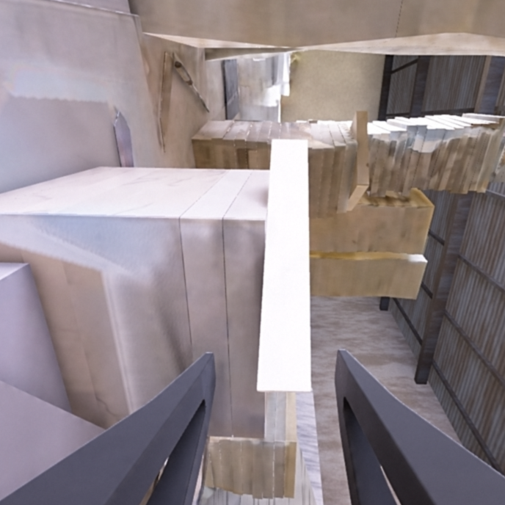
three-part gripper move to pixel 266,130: 2.3 cm left, then 6.6 cm up, then 36.7 cm forward.
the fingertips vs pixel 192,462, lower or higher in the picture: Higher.
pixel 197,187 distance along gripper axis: 5.9 cm.
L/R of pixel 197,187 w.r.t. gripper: Left.
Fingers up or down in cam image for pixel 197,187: Up.
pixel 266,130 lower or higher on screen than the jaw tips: Higher.
